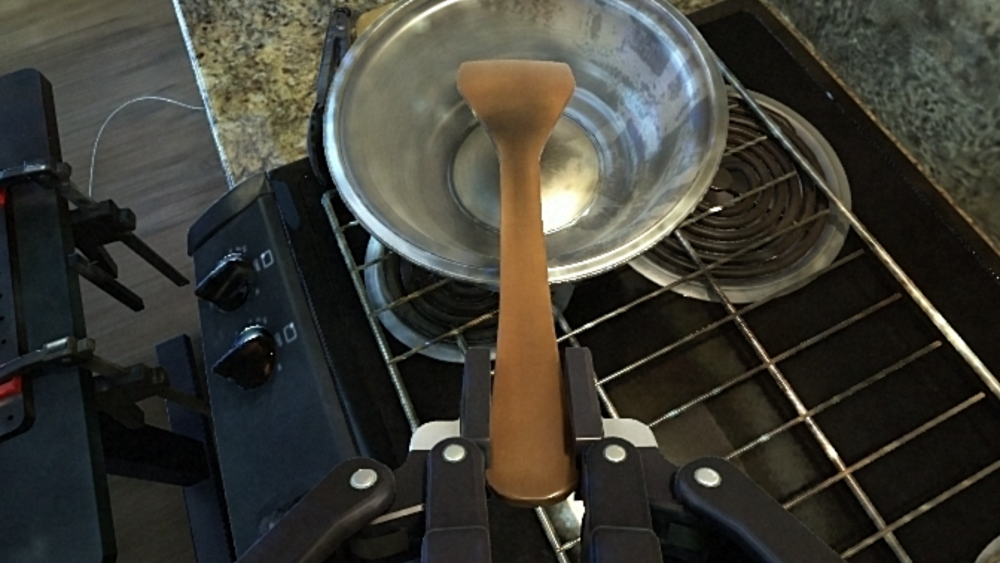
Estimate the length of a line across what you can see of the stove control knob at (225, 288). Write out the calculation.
Physical size: about 5.2 cm
Endpoints: (211, 303), (251, 262)
Size in the image = sqrt((251 - 211)^2 + (303 - 262)^2) = 57 px
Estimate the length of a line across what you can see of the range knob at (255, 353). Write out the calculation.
Physical size: about 4.9 cm
Endpoints: (233, 380), (271, 335)
Size in the image = sqrt((271 - 233)^2 + (380 - 335)^2) = 59 px
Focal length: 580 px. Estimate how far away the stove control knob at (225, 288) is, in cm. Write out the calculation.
Depth = focal length * physical size / size in the image = 580 * 5.2 / 57 = 52.9 cm
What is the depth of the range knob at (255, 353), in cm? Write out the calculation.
Depth = focal length * physical size / size in the image = 580 * 4.9 / 59 = 48.2 cm
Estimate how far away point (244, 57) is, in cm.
63.5
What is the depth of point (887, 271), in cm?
48.7
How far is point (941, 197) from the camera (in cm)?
51.4
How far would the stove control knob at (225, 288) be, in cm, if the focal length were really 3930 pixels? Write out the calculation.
Depth = focal length * physical size / size in the image = 3930 * 5.2 / 57 = 358.5 cm
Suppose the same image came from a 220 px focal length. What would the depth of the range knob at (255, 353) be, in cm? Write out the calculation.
Depth = focal length * physical size / size in the image = 220 * 4.9 / 59 = 18.3 cm
